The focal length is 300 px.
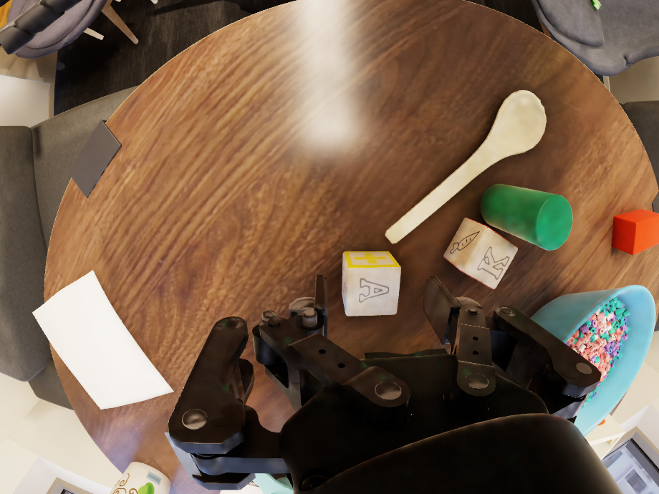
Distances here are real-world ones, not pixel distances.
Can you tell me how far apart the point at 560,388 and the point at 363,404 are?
0.232 ft

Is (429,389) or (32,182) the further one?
(32,182)

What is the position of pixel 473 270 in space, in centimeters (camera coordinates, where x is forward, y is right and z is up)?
(16.0, 8.3, -1.4)

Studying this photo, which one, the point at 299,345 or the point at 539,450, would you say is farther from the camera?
the point at 299,345

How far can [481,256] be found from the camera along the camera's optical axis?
0.158m

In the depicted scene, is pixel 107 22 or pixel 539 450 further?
pixel 107 22

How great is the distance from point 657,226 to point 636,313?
0.088 meters

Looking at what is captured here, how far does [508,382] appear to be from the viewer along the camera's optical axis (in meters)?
0.081

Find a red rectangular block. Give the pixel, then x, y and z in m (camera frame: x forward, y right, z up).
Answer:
(631, 240), at (0.168, 0.261, 0.004)

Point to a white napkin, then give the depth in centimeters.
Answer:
(105, 358), 20.3 centimeters

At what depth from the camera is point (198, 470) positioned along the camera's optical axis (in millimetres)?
65

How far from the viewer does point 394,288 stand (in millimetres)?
161

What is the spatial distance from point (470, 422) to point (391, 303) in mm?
98

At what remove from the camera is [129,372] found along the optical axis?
20.7cm

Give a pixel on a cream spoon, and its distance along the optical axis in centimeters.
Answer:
(522, 121), 16.3 centimeters

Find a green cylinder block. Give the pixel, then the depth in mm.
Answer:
(548, 216), 123 mm

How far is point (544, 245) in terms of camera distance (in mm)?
127

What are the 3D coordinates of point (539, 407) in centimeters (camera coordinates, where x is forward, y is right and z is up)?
(6.8, 6.4, -4.9)

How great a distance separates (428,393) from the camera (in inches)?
3.19

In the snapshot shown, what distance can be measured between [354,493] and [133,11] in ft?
5.246

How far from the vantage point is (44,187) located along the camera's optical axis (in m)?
0.646
